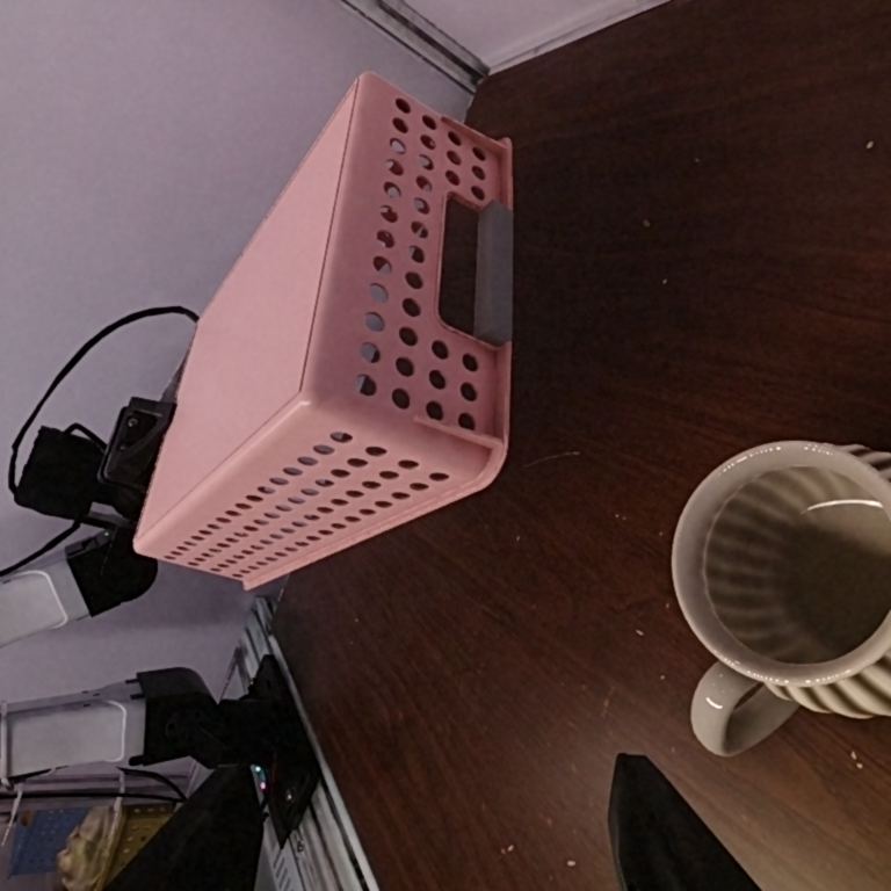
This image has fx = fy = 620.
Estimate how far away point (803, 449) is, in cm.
22.2
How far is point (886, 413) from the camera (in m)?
0.275
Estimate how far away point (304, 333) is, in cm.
24.4
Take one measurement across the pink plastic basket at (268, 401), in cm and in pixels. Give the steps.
True span ≈ 27.0 cm
Edge pixels: (299, 567), (433, 110)
Span in pixels = √((433 − 299)² + (567 − 110)²) = 476 px
